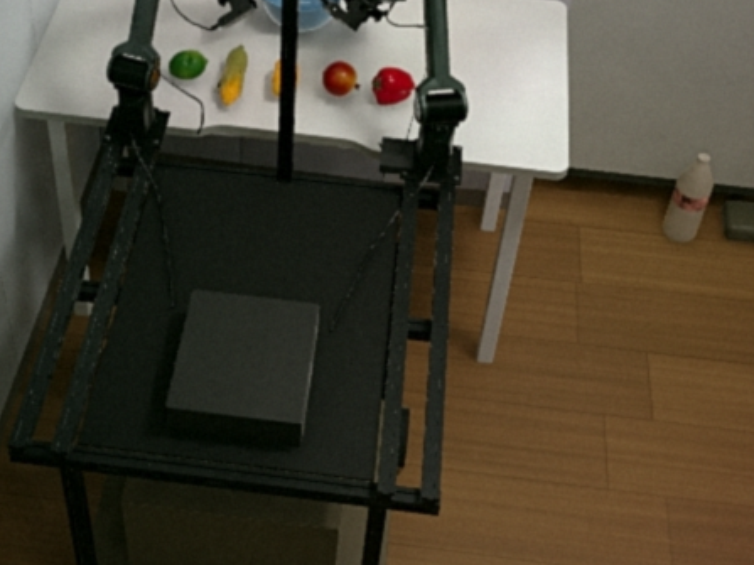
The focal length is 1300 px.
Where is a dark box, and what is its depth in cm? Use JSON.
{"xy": [269, 365], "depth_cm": 222.0}
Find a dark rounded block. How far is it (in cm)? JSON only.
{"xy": [749, 220], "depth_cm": 357.8}
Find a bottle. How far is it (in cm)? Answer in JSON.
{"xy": [697, 179], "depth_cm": 343.7}
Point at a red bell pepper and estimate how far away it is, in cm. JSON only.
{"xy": [393, 90], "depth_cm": 280.1}
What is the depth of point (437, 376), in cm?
227.1
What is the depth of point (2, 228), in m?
2.88
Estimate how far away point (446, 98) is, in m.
2.53
